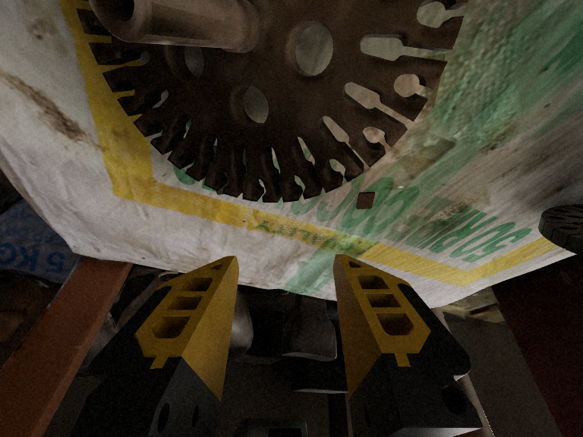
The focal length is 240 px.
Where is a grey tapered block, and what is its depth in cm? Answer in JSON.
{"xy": [313, 328], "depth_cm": 45.5}
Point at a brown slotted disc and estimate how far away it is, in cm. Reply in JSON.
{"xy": [227, 27], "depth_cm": 8.0}
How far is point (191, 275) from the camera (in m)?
0.108
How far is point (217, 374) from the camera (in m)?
0.102
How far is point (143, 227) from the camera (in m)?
0.300
